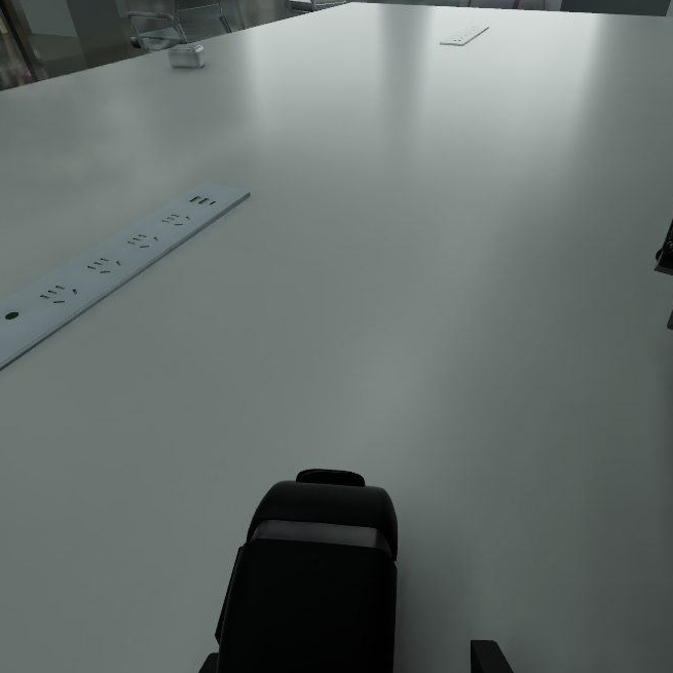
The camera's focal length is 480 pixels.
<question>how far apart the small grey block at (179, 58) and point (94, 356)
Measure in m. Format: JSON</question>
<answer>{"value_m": 0.844}</answer>
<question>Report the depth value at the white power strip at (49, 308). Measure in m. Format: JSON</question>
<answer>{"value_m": 0.342}</answer>
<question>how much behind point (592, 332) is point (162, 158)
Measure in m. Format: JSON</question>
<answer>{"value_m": 0.261}</answer>
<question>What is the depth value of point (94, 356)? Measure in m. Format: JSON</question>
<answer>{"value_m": 0.310}</answer>
